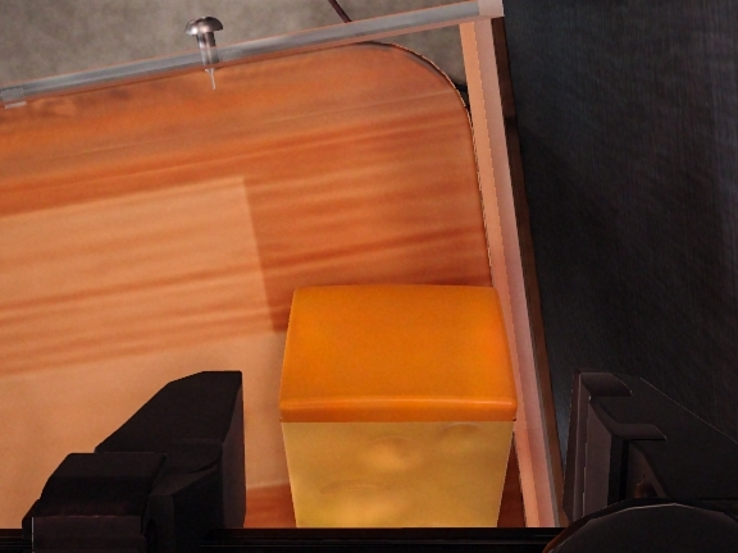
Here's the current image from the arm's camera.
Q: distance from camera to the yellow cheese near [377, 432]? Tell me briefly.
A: Estimated at 6.6 in.
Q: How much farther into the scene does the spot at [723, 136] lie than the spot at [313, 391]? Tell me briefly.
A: By about 3.2 in.
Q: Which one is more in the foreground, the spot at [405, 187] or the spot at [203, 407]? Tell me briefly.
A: the spot at [203, 407]
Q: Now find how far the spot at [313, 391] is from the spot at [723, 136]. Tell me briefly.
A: Approximately 5.3 in.
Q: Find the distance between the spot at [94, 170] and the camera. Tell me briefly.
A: The camera is 7.4 in from the spot at [94, 170].
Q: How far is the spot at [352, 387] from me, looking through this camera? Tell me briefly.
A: I'd say 6.4 in.
